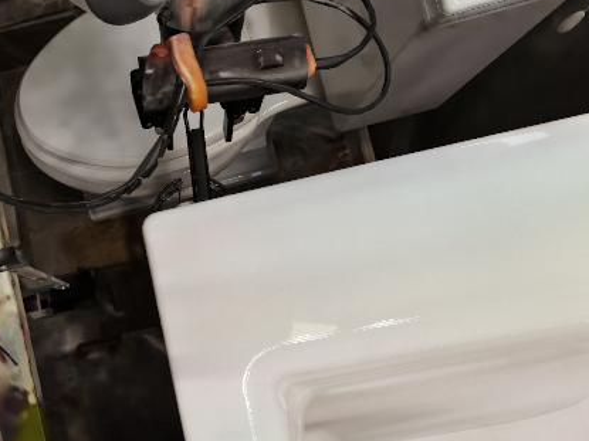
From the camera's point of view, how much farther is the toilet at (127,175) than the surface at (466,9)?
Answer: 27.6 centimetres.
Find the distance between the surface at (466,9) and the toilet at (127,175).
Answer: 54.2 centimetres.
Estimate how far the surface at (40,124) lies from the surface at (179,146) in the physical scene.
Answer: 26.6 centimetres.
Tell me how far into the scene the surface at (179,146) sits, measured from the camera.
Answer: 87.4 centimetres.
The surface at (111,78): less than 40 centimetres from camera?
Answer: No.
